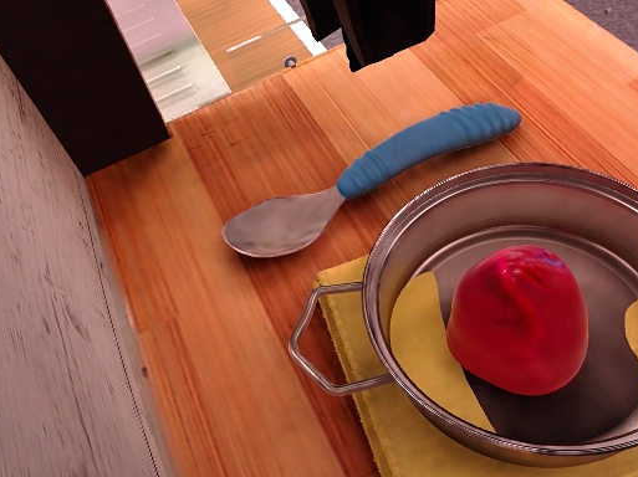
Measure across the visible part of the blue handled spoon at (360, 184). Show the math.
Actual span ≈ 12.9 cm
Opposite edges: (234, 249), (510, 108)
Apparent span = √((510 - 234)² + (249 - 108)²) = 310 px
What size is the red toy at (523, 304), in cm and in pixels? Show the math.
Actual span ≈ 4.6 cm
Opposite edges: (506, 389), (535, 246)
Apparent span = √((535 - 506)² + (389 - 246)²) = 146 px
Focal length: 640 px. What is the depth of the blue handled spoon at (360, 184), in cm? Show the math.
Distance from the camera = focal length × actual span / apparent span = 640 × 12.9 / 310 = 26.6 cm
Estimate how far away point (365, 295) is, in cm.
19.8
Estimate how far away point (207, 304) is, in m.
0.25
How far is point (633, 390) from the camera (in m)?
0.19
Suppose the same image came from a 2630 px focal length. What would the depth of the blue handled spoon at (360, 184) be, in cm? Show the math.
Distance from the camera = focal length × actual span / apparent span = 2630 × 12.9 / 310 = 109.4 cm
